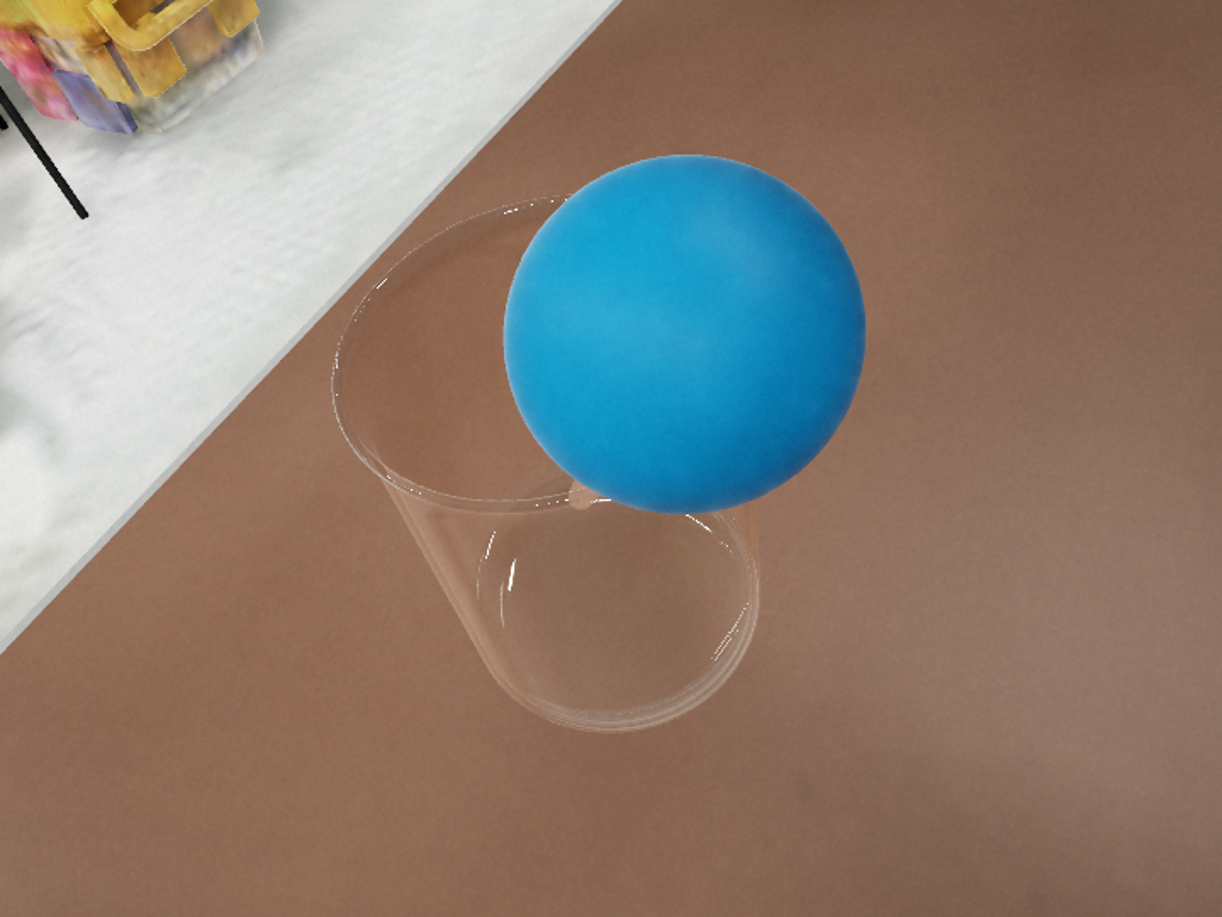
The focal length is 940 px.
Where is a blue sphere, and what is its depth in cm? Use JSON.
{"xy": [683, 379], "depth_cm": 7.6}
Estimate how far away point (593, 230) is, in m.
0.081
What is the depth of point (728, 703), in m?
0.268
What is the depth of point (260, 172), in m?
0.518
